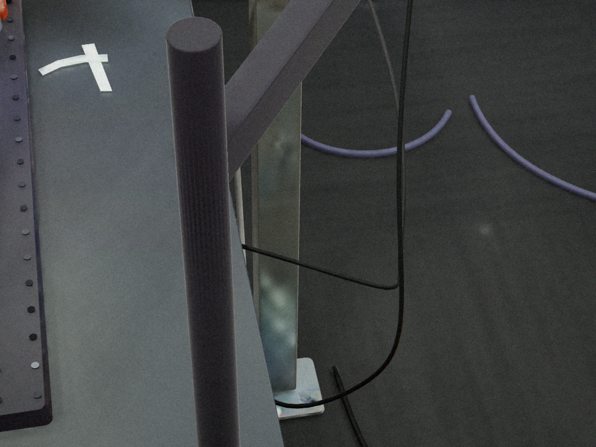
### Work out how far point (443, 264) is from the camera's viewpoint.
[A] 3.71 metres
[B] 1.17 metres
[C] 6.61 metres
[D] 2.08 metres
D

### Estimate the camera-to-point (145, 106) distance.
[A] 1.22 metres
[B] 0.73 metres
A

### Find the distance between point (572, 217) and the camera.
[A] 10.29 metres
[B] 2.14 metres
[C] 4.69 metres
B

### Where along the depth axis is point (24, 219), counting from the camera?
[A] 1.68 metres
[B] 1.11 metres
B

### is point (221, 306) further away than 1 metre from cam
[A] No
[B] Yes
A

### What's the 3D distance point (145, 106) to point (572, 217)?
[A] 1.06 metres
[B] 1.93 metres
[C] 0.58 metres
A

